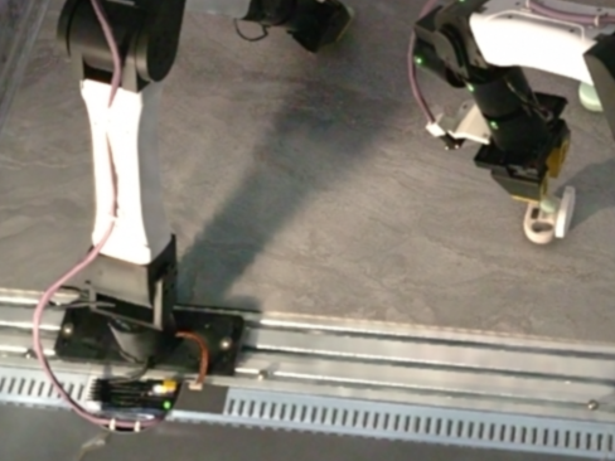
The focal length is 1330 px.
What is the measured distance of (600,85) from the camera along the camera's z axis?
3.489ft

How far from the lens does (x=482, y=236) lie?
1.477 m

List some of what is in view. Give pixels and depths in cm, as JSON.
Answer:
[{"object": "white oval charging case", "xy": [545, 228], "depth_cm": 145.9}]

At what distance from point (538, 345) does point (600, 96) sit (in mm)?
396

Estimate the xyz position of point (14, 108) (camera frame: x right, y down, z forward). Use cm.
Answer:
(-35.5, -14.8, 166.9)

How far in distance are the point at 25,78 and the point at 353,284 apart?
1.707ft

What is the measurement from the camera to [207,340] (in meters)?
1.444

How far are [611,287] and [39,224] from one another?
2.154 ft

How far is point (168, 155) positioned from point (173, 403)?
325mm

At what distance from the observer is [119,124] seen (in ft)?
4.095

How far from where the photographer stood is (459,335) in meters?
1.415

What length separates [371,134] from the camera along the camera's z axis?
5.169ft

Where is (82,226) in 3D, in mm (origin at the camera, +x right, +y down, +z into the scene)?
(-256, -5, 1559)

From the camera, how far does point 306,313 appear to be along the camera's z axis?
4.774 feet

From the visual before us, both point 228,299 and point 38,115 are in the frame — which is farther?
point 38,115

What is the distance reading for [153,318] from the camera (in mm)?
1383

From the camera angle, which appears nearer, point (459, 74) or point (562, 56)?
point (562, 56)

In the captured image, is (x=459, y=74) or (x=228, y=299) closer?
(x=459, y=74)
